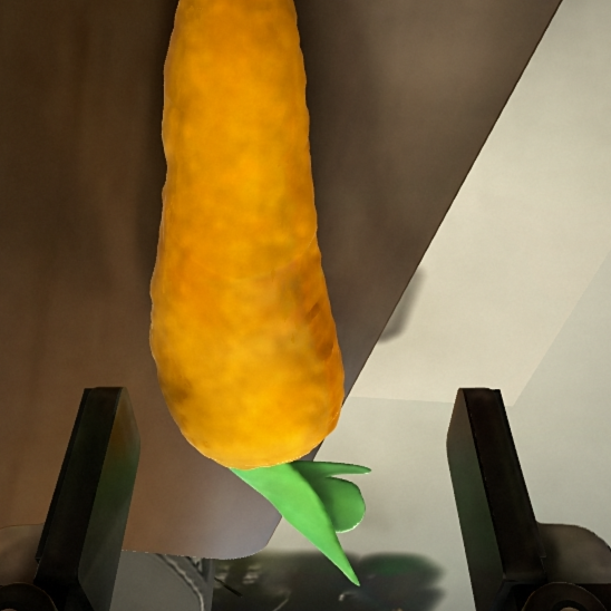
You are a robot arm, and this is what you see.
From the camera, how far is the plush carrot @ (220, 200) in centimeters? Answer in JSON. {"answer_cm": 11.0}
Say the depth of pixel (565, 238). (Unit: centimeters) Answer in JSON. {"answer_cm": 108.9}
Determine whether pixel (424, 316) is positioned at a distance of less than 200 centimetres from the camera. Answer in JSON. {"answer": true}
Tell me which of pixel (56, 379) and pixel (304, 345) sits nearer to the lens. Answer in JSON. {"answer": "pixel (304, 345)"}
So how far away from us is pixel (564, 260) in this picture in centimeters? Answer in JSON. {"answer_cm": 112.3}
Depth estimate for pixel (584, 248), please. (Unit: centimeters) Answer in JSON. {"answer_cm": 110.6}
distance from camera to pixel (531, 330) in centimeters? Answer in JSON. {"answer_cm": 124.4}
